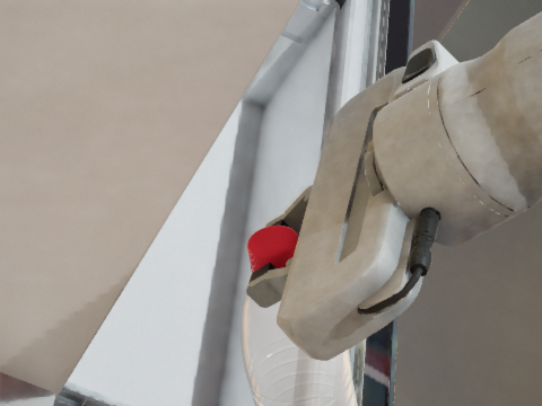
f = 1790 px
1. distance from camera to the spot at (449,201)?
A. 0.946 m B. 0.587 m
A
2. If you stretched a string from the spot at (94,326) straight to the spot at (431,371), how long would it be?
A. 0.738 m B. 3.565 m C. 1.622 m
C
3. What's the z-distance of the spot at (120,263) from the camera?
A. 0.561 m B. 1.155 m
B
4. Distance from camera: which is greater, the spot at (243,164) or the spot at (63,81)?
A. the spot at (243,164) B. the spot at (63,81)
A
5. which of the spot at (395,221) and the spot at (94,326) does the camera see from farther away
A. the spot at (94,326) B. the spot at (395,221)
A
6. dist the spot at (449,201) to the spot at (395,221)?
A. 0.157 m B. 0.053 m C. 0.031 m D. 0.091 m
C
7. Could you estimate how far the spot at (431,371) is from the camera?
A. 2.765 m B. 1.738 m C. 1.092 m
A
